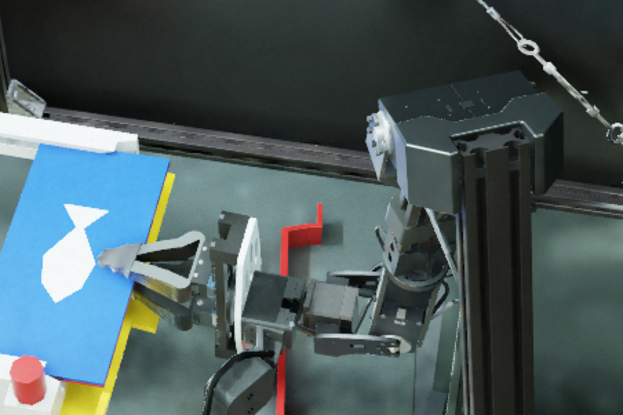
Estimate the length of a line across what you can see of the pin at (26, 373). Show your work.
Real size ≈ 3.7 cm
Opposite edges: (23, 355), (33, 405)
Size in the image = √((33 − 23)² + (405 − 355)²) = 51 px
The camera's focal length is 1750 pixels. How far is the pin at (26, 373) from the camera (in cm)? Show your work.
Distance = focal length × real size ÷ size in the image = 1750 × 3.7 ÷ 51 = 127.0 cm
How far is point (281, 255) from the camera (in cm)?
145.7
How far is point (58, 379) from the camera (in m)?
1.264
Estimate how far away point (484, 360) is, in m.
1.061
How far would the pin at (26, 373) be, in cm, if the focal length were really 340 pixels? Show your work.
Distance = focal length × real size ÷ size in the image = 340 × 3.7 ÷ 51 = 24.7 cm
